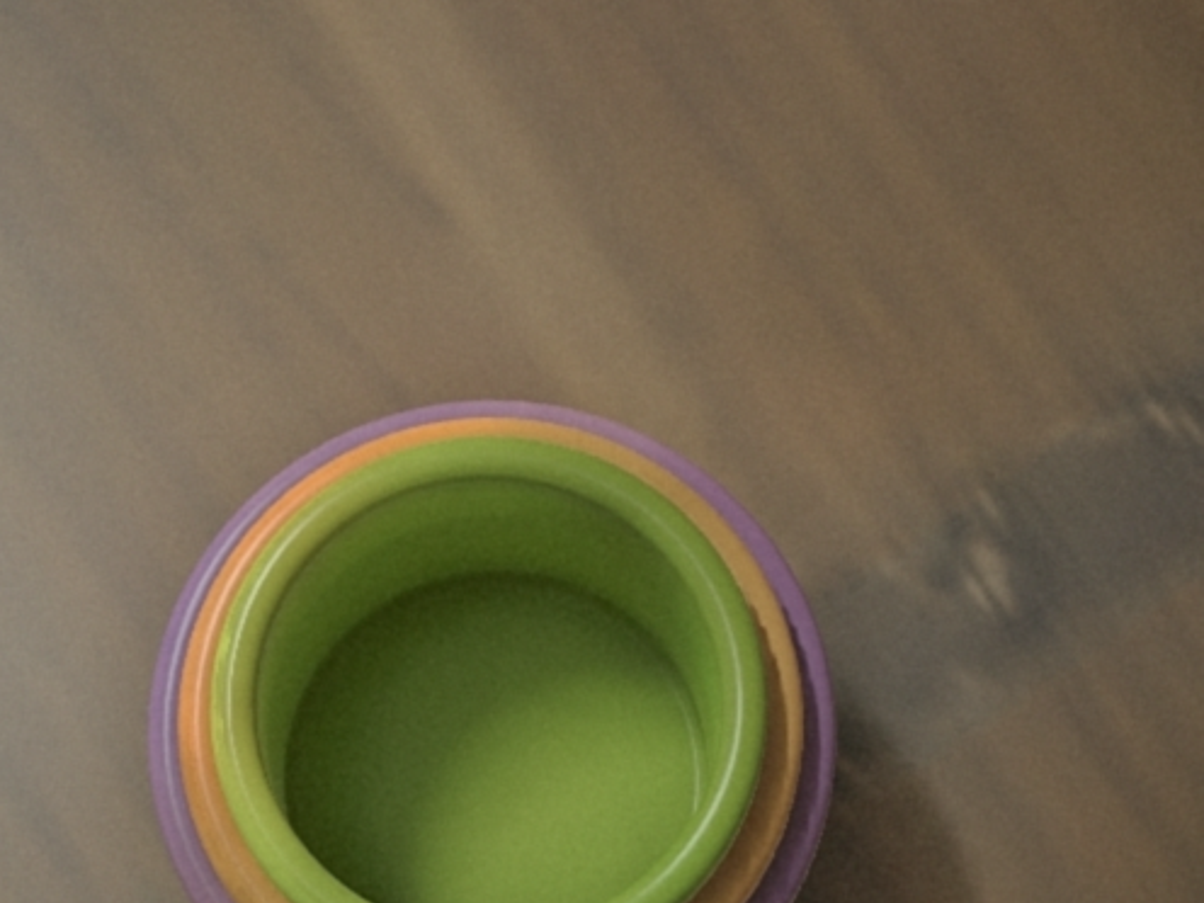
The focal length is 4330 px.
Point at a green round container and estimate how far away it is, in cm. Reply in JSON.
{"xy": [474, 603], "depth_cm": 42.4}
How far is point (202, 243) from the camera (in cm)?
44.8
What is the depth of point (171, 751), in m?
0.40
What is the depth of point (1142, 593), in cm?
43.5
